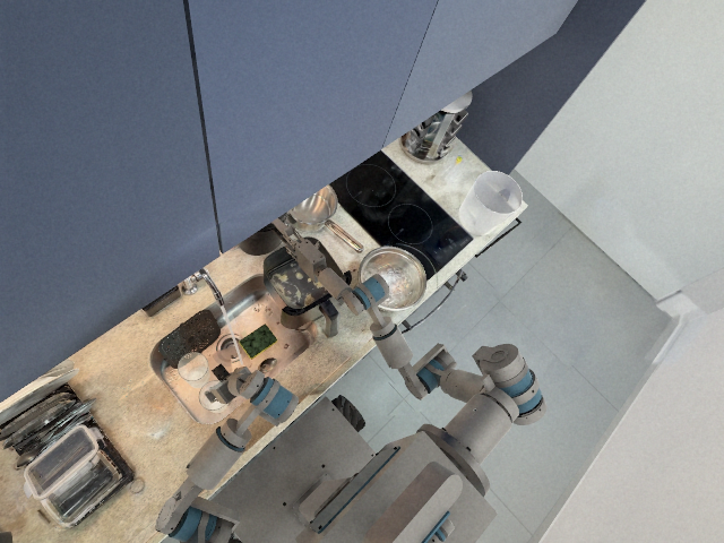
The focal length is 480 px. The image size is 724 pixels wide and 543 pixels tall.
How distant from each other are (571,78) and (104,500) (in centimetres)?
167.6

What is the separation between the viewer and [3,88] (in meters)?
0.36

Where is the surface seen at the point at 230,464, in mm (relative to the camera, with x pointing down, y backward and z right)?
(371, -925, -254)

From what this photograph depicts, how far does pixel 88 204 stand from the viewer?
51.9 centimetres

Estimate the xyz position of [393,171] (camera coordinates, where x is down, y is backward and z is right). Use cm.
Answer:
(-36.3, -174.4, 11.3)

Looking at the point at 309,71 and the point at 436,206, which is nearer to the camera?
the point at 309,71

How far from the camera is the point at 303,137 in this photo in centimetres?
75.0

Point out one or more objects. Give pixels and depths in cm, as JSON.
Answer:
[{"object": "black dish rack", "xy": [120, 464], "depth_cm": 120.9}, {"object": "translucent plastic jug", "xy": [482, 212], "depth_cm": 156.7}, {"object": "clear food container", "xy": [50, 467], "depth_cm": 114.5}]

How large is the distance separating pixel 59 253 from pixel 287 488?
4.824 ft

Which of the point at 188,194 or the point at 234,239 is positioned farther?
the point at 234,239

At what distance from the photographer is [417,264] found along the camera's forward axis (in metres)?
1.49

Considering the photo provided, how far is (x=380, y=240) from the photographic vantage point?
161.5 cm

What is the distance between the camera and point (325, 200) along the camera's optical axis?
1.63 m

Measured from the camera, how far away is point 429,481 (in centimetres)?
65.4

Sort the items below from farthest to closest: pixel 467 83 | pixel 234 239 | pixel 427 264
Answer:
pixel 427 264, pixel 467 83, pixel 234 239

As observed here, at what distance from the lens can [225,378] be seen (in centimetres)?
107.2

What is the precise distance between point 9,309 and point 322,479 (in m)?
1.46

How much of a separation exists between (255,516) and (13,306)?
1.42 metres
